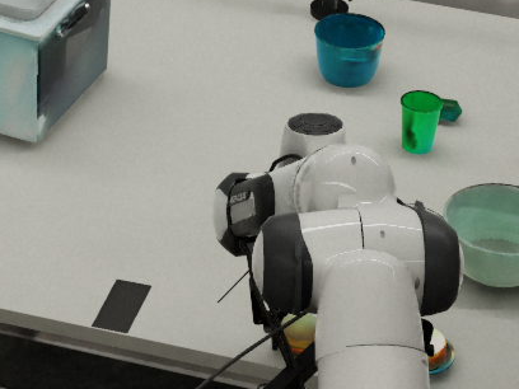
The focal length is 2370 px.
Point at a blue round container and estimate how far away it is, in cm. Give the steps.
Location: (340, 42)
Endpoints: (317, 50), (381, 50)
Size in pixels = 381 - 317 = 64 px
Real size ~ 9.7 cm
Distance from the camera = focal length * real size / size in pixels = 2370 * 9.7 / 64 = 359.2 cm
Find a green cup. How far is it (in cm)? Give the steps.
Location: (421, 123)
Endpoints: (421, 90), (421, 153)
Size in pixels = 153 - 90 = 63 px
Real size ~ 9.2 cm
Distance from the camera = focal length * real size / size in pixels = 2370 * 9.2 / 63 = 346.1 cm
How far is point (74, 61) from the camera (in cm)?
351.0
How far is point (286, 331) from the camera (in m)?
3.051
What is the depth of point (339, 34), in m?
3.670
